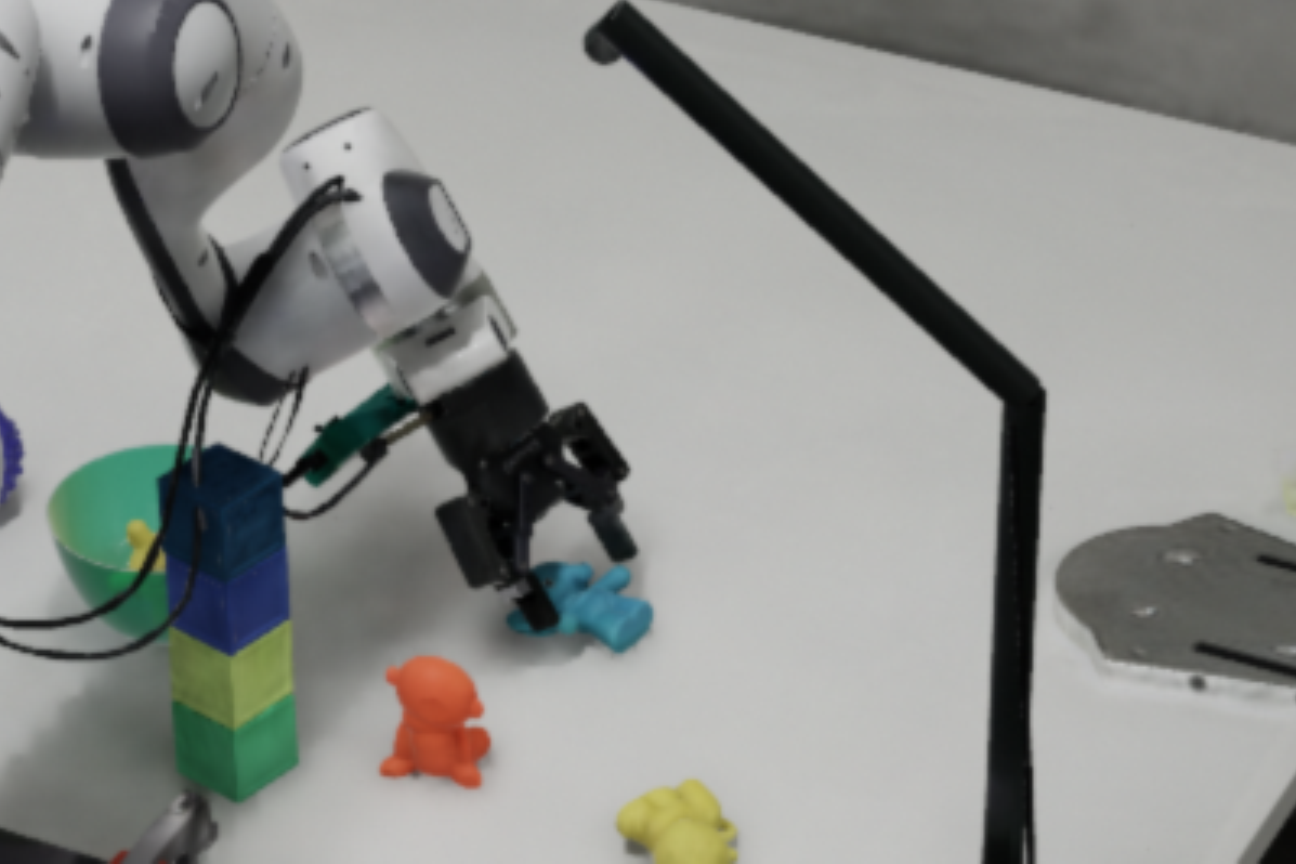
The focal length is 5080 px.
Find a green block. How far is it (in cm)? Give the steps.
Position in the image: (277, 755)
Endpoints: (175, 754), (298, 744)
Size in pixels = √((298 − 175)² + (754 − 744)²) = 123 px
Real size ≈ 7.6 cm
Depth = focal length × real size ÷ size in pixels = 5080 × 7.6 ÷ 123 = 313.9 cm
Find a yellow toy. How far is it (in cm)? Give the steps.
Position in the image: (657, 813)
Endpoints: (617, 821), (726, 821)
Size in pixels = 726 − 617 = 109 px
Real size ≈ 6.7 cm
Depth = focal length × real size ÷ size in pixels = 5080 × 6.7 ÷ 109 = 312.3 cm
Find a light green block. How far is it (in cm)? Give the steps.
Position in the image: (225, 686)
Endpoints: (172, 680), (291, 673)
Size in pixels = √((291 − 172)² + (680 − 673)²) = 119 px
Real size ≈ 7.3 cm
Depth = focal length × real size ÷ size in pixels = 5080 × 7.3 ÷ 119 = 311.6 cm
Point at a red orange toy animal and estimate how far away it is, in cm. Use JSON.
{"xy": [436, 732], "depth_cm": 311.5}
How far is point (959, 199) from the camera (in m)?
3.741
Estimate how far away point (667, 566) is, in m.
3.333
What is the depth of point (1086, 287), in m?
3.627
